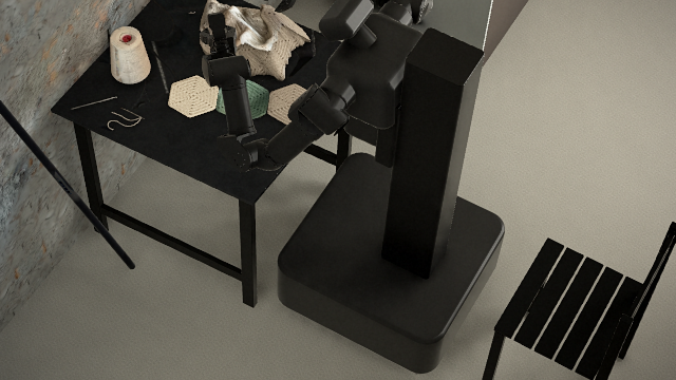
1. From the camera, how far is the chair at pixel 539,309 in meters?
around 4.36 meters
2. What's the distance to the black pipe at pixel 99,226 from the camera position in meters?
around 4.58 meters
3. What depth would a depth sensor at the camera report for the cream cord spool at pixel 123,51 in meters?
around 4.30 meters
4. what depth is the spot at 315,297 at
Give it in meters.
around 4.57 meters
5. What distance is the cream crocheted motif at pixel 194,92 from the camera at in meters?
around 4.42 meters
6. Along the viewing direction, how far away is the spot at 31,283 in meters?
around 4.78 meters
